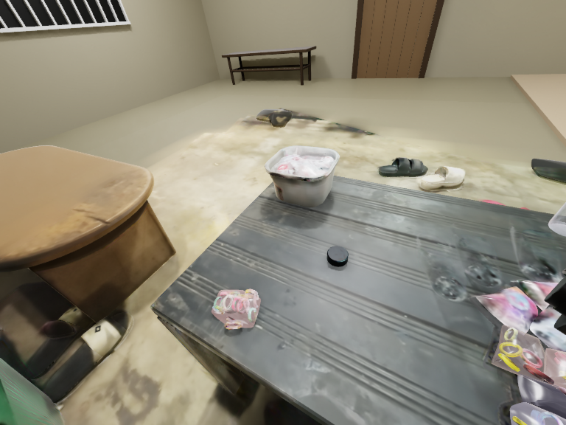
**Question:** The white tub at <311, 195>: how much farther than the filled clear packet at <242, 314> (inches)?
**Answer:** approx. 6.4 inches

**Question:** Depth to the point at <306, 189>, please. In inches, please.
**Answer:** approx. 18.8 inches

**Question:** Quick one: the point at <329, 251> or the point at <298, 151>, which is farther out from the camera?
**Answer:** the point at <298, 151>

